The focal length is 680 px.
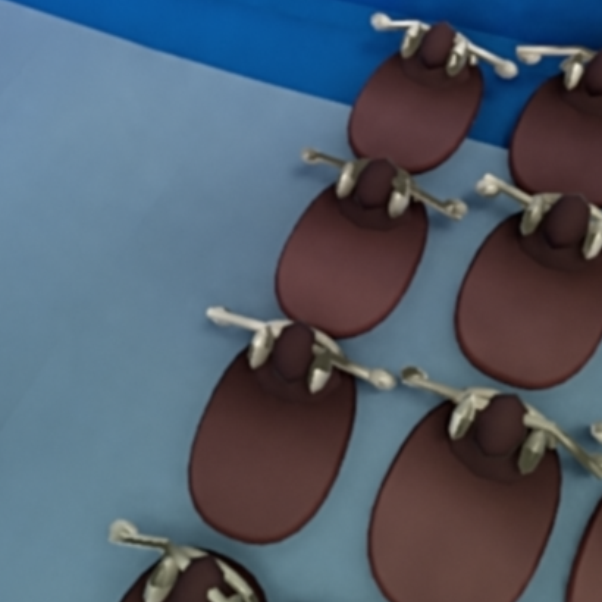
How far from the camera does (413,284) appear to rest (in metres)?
0.124

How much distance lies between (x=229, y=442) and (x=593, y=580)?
5.7cm

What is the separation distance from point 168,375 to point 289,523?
1.36 inches

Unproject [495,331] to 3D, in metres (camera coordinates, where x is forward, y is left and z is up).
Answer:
(0.115, -0.033, -0.005)

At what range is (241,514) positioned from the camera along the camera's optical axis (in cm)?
10.7

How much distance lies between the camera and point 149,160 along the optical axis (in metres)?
0.146

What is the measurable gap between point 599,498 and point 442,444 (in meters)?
0.024

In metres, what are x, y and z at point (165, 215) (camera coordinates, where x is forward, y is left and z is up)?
(0.138, 0.028, 0.017)

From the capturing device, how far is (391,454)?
111 millimetres

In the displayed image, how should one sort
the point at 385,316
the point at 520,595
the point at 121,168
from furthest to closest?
the point at 121,168 > the point at 385,316 > the point at 520,595

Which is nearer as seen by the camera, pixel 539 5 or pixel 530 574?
pixel 530 574

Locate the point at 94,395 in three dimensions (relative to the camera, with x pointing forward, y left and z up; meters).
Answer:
(0.123, 0.037, -0.017)

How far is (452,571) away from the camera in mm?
99

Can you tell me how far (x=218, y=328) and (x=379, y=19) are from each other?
7.6 cm

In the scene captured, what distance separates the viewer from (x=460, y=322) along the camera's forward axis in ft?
0.382

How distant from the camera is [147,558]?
109 mm

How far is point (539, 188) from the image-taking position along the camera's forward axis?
0.126 metres

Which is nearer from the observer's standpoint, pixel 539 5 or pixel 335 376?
pixel 335 376

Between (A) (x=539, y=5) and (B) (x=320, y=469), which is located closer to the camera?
(B) (x=320, y=469)

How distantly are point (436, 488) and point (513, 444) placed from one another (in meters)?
0.014

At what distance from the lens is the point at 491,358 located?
0.113 metres

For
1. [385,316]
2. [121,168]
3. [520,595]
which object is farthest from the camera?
[121,168]

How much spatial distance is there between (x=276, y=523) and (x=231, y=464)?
12mm
